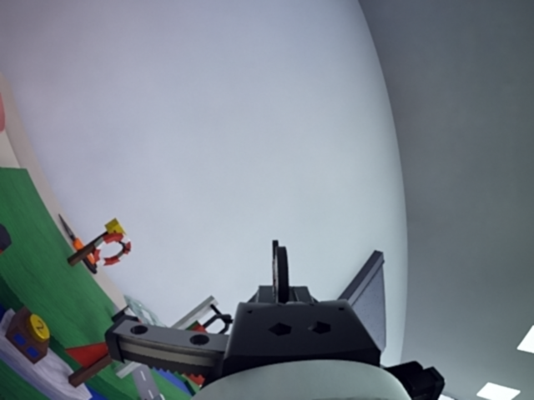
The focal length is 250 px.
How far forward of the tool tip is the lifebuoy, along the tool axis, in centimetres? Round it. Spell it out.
fifteen centimetres
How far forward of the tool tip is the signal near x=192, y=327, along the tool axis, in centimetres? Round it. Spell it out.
five centimetres
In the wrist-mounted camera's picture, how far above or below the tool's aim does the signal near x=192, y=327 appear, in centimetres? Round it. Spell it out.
down seven centimetres
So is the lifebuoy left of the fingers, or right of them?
left
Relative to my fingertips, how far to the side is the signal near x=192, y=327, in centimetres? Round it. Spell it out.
left eight centimetres
